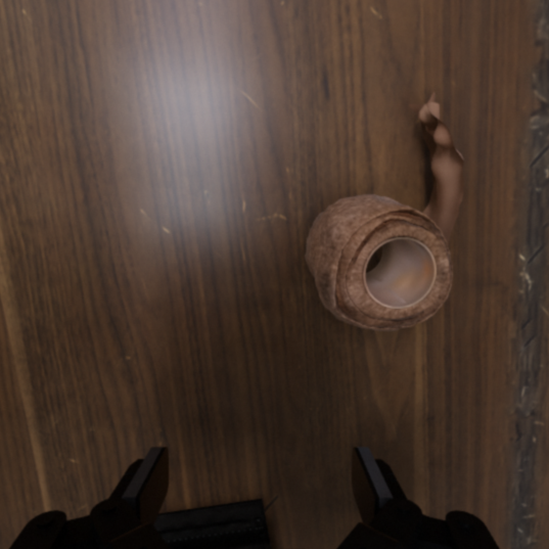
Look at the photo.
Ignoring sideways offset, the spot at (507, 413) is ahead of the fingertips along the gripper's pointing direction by 9 centimetres.
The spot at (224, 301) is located 11 centimetres from the end effector's fingertips.
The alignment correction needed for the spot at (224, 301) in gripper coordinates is 3 centimetres to the left and 6 centimetres up.
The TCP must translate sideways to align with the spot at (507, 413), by 18 centimetres to the right.
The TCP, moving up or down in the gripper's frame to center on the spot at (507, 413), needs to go 2 centimetres down.
